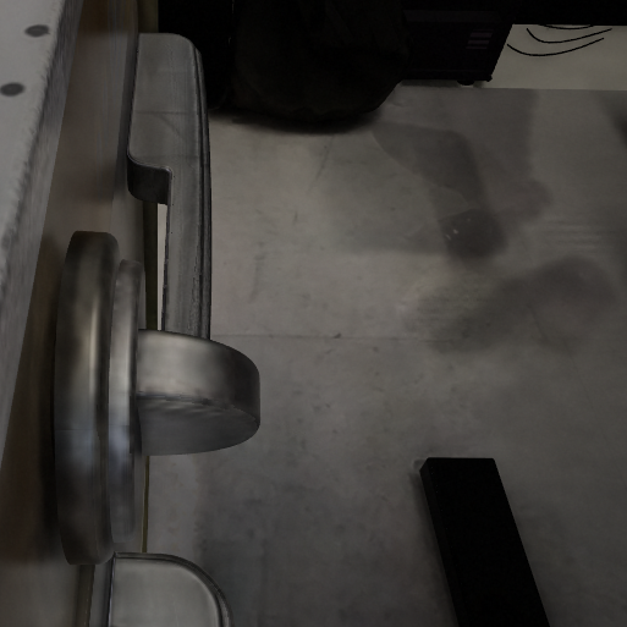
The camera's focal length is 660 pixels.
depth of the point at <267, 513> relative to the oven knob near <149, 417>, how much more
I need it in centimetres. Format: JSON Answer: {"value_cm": 55.2}
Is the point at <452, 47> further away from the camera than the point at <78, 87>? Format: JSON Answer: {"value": true}
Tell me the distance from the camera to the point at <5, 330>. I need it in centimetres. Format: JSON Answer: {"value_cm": 5.8}
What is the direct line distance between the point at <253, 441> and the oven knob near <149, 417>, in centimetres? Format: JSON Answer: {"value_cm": 62.2}
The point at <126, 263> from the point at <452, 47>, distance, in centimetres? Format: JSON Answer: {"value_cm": 121.8}
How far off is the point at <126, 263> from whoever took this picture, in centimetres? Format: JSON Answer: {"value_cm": 10.6}
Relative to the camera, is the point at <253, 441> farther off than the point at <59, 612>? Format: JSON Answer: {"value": true}
